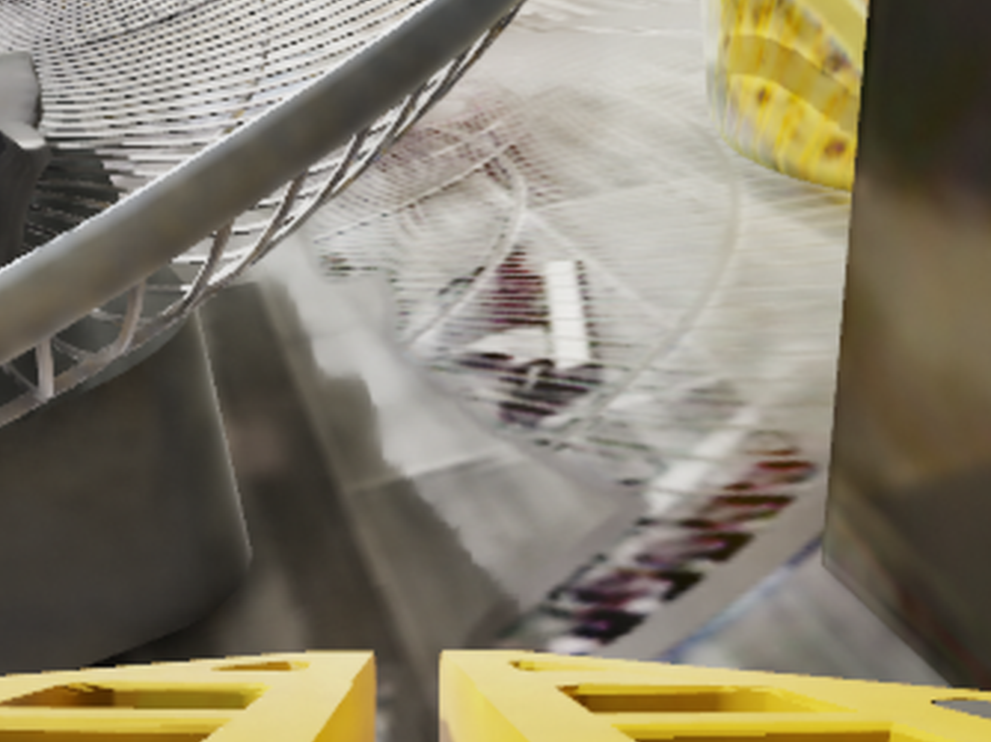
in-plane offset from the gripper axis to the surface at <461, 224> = right: 1.0 inches, up: 0.8 inches
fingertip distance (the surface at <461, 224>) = 11.9 inches
